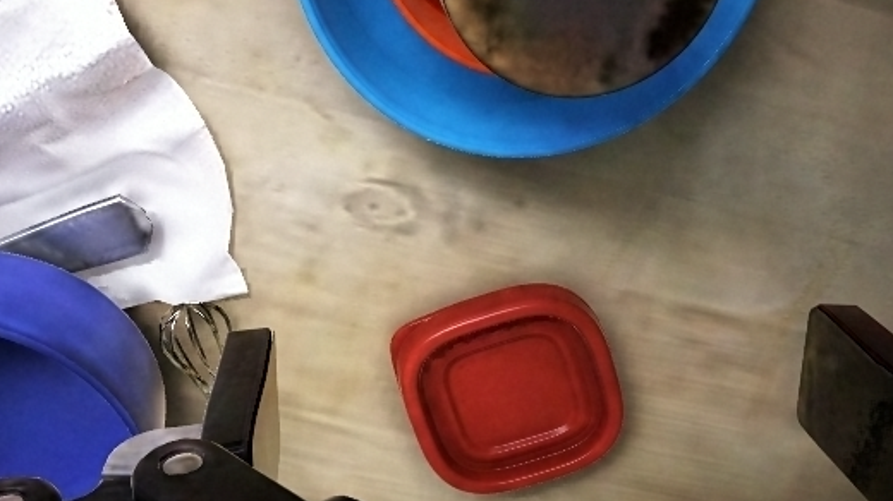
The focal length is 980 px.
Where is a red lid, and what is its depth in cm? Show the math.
Location: (516, 357)
Endpoints: (410, 422), (613, 355)
Apparent size = √((613 - 410)² + (422 - 355)²) = 214 px
Physical size ≈ 6.7 cm
Depth = focal length × physical size / apparent size = 980 × 6.7 / 214 = 30.7 cm
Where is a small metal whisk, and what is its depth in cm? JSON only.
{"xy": [176, 314], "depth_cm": 30.0}
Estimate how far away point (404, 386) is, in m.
0.306
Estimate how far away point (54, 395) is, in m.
0.310
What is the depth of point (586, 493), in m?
0.337
